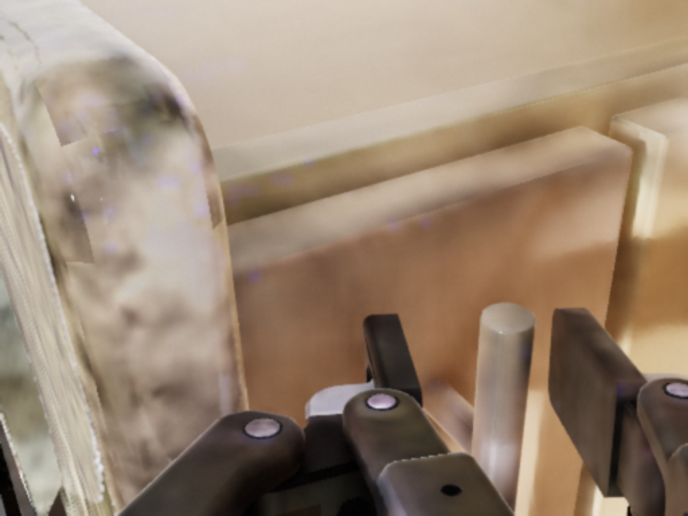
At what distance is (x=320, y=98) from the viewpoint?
211 mm

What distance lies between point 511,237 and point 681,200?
60 mm

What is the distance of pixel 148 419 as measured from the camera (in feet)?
0.406

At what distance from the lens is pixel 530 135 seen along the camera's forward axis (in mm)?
205

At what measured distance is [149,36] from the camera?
267mm

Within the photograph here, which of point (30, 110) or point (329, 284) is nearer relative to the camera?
point (30, 110)

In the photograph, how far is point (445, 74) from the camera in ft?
0.737

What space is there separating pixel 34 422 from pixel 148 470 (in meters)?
0.183

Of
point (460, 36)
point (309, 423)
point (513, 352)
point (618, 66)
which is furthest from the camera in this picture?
point (460, 36)

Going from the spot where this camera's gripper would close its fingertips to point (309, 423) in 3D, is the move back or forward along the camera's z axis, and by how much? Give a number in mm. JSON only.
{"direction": "back", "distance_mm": 42}

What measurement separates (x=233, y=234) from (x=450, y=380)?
0.230ft

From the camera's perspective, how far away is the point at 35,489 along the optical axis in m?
0.307

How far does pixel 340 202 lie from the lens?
0.177m

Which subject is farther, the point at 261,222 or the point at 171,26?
the point at 171,26

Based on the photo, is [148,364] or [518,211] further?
[518,211]

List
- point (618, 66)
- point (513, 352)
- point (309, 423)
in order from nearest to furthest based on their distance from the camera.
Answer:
point (309, 423)
point (513, 352)
point (618, 66)

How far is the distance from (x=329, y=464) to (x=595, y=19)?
0.206m

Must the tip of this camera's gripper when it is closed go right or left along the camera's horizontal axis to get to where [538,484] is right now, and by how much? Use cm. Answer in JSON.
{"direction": "right", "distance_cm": 3.1}

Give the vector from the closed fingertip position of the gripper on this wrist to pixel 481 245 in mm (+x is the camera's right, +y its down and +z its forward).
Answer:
(4, -23, 15)

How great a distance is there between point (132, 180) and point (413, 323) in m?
0.093

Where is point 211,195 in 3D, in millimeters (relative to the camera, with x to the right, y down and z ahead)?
(-19, -9, 115)

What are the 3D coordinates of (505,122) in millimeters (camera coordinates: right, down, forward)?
(40, -33, 199)

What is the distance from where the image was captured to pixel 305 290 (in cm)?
16.5

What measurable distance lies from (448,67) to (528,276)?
0.068 meters

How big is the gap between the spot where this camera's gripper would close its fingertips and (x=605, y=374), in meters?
0.037

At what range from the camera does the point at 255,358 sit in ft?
0.544

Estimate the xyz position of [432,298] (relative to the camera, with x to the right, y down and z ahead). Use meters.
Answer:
(0.020, 0.009, 0.185)
